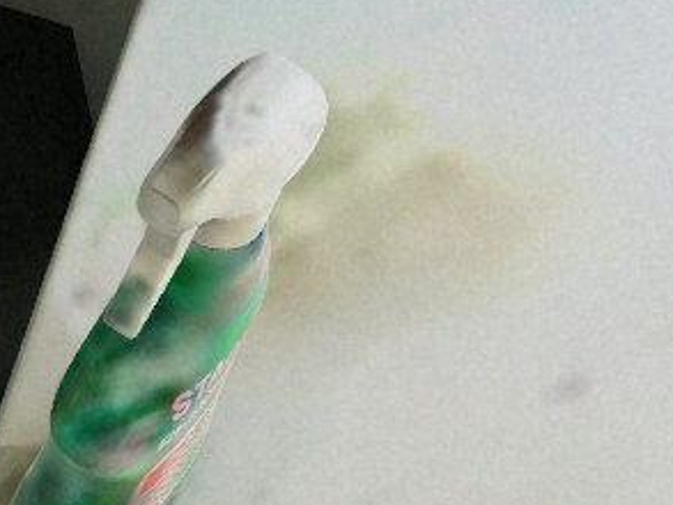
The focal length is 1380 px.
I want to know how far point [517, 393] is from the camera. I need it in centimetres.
72.2 cm
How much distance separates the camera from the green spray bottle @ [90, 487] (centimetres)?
52.3 cm
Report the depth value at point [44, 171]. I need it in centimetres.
195.2 cm
